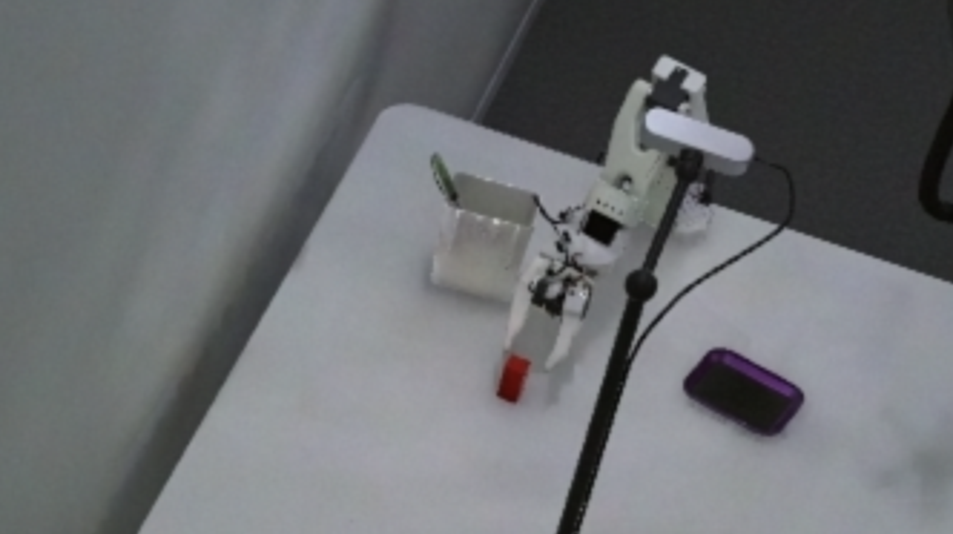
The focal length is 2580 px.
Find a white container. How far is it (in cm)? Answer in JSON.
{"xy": [486, 256], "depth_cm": 248.9}
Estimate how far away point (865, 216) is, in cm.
403.5
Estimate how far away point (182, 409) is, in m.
2.430
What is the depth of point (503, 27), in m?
3.911
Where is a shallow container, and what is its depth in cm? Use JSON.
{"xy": [733, 380], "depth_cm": 251.5}
